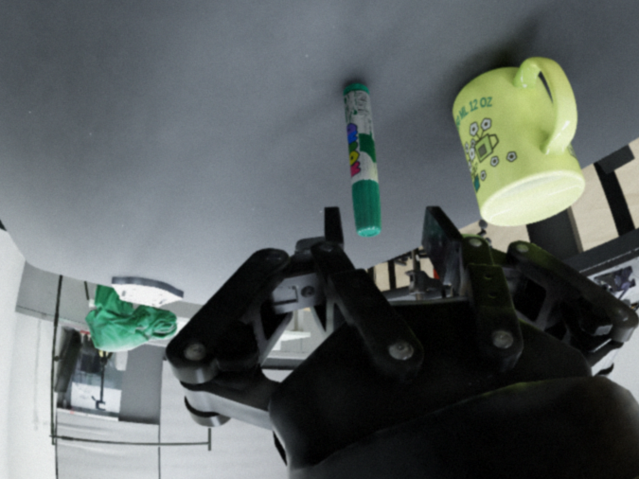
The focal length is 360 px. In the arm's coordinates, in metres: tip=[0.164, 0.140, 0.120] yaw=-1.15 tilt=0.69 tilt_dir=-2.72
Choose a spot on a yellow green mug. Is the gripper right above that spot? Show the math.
Yellow green mug: at (505, 136)
Going straight down, the gripper lands at: (360, 54)
Gap right in the picture ≈ 0.095 m
Gap up in the picture ≈ -0.011 m
Picture right, in the arm's axes = (cos(yaw), sin(yaw)) = (cos(-1.15), sin(-1.15)) = (0.408, -0.913)
Picture up, in the arm's axes = (-sin(yaw), cos(yaw)) = (0.913, 0.408)
Move = gap right × picture right + gap up × picture up = 0.095 × (0.408, -0.913) + (-0.011) × (0.913, 0.408) = (0.029, -0.091) m
New position = tip + move = (0.164, 0.140) + (0.029, -0.091) = (0.193, 0.049) m
Length of the move = √(0.029² + (-0.091)²) = 0.096 m
Lined up (within 0.02 m)? 0.096 ≥ 0.02, so no
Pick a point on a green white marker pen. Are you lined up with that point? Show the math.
Green white marker pen: at (356, 94)
Going straight down, the gripper lands at: (360, 54)
Gap right in the picture ≈ -0.003 m
Gap up in the picture ≈ -0.024 m
Picture right, in the arm's axes = (cos(yaw), sin(yaw)) = (cos(-1.15), sin(-1.15)) = (0.408, -0.913)
Picture up, in the arm's axes = (-sin(yaw), cos(yaw)) = (0.913, 0.408)
Move = gap right × picture right + gap up × picture up = -0.003 × (0.408, -0.913) + (-0.024) × (0.913, 0.408) = (-0.023, -0.007) m
New position = tip + move = (0.164, 0.140) + (-0.023, -0.007) = (0.141, 0.133) m
Length of the move = √((-0.023)² + (-0.007)²) = 0.024 m
Lined up (within 0.02 m)? 0.024 ≥ 0.02, so no
